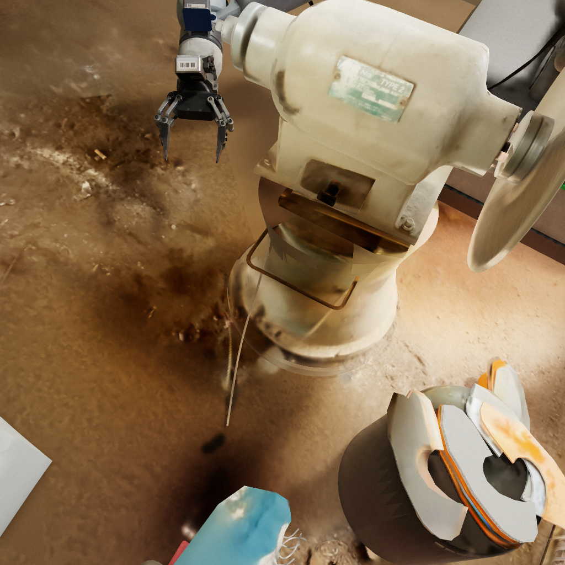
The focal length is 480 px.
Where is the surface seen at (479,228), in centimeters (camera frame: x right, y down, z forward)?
(24.1, -6.6, 58.6)

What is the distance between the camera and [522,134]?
1.555 feet

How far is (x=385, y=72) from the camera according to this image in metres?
0.456

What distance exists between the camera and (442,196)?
1.022 meters

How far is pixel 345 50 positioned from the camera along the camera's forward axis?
0.461 m

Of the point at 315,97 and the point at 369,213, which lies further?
the point at 369,213

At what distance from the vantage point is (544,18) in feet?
3.474

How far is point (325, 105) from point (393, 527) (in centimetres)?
50.9

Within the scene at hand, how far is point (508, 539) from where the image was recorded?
1.742 feet

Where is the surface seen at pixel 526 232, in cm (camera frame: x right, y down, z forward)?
(21.0, -4.3, 41.3)

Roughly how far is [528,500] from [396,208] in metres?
0.375

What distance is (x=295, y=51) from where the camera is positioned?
1.576 feet

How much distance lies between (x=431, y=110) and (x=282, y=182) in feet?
0.656

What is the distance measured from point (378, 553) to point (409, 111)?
611 millimetres

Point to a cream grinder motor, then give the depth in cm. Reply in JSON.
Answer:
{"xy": [400, 137], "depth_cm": 47.6}

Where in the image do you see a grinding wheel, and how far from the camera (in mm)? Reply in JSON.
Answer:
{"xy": [496, 226], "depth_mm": 503}

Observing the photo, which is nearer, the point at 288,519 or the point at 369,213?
the point at 288,519

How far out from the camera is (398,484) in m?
0.557
